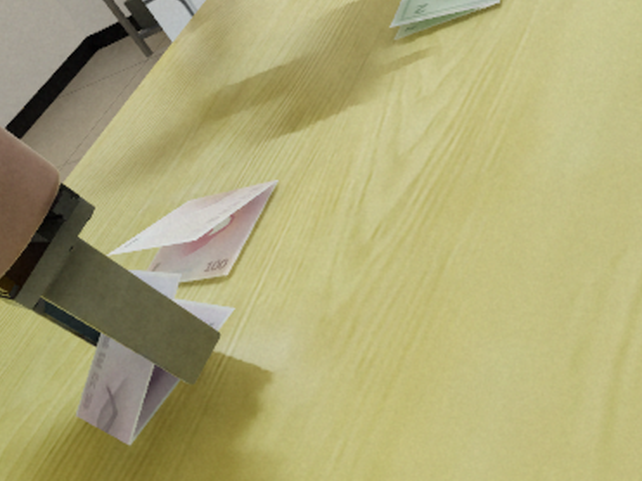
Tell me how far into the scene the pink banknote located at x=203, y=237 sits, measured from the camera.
42.8 centimeters.

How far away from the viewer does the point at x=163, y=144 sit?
58.0 centimeters.

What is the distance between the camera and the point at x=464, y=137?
36.6 centimeters.

